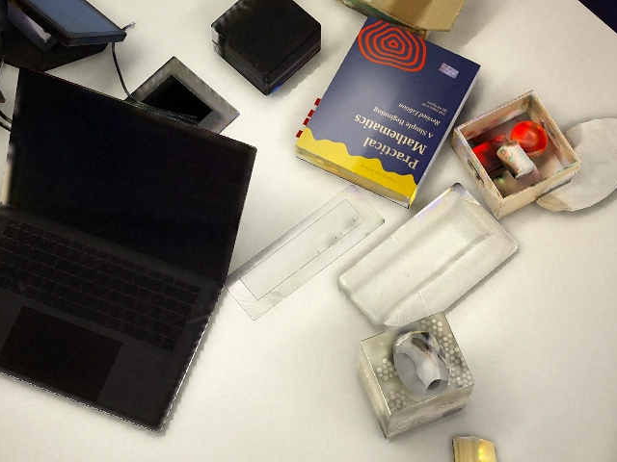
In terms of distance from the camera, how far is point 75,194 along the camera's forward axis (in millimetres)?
2072

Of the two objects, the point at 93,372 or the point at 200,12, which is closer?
the point at 93,372

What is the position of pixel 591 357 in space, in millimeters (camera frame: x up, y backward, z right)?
(-174, -2042, 389)

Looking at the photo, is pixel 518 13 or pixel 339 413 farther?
pixel 518 13

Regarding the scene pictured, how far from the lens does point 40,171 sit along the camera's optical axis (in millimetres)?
2072

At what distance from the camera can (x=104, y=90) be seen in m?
2.197

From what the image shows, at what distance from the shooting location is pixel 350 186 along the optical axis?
2.138m

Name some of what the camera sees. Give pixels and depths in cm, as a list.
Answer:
- white plastic tray (406, 272): 207.1 cm
- black box (259, 40): 215.2 cm
- gray tissue box (439, 385): 194.2 cm
- laptop (70, 313): 205.1 cm

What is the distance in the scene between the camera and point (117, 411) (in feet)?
6.560

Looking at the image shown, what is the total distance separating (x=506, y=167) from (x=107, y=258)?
575 mm

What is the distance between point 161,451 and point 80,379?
14.8 centimetres

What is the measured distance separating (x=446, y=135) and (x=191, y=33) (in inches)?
16.37

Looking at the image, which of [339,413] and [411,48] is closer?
[339,413]

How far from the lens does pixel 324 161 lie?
211.8cm

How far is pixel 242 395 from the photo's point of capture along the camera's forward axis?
202.1cm

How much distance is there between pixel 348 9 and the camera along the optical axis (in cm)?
225.0

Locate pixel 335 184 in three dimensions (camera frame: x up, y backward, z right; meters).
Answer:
(0.067, -2.140, 0.038)

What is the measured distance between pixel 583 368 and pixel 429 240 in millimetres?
277
